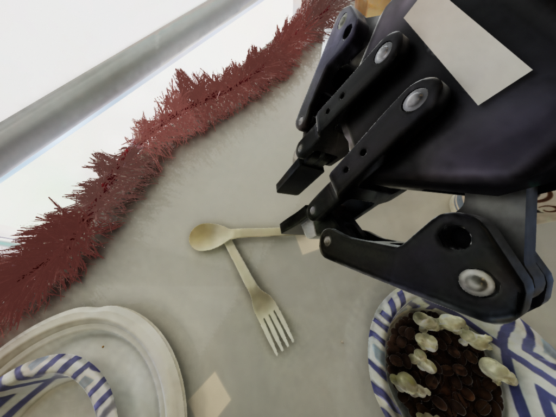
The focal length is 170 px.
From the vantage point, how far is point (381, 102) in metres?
0.065

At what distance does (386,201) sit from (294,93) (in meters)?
0.336

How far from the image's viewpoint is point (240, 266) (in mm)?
198

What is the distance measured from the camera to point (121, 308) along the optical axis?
17.5 cm

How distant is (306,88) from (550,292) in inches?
15.56

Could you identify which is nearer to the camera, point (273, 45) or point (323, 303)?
point (323, 303)

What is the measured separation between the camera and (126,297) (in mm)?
200

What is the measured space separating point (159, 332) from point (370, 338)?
0.195 metres

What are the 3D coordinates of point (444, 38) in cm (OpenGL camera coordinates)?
(4.6, 4.7, -4.8)

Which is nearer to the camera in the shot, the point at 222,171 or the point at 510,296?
the point at 510,296

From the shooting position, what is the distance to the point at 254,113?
32.0 centimetres

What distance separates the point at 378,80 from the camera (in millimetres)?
62

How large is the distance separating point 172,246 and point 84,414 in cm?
15.6

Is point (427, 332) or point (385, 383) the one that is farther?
point (427, 332)

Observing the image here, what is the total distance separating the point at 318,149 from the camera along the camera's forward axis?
0.102 m

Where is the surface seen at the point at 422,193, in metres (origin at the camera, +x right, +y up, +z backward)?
(0.198, 0.021, -0.237)

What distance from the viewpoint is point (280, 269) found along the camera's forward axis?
205 millimetres

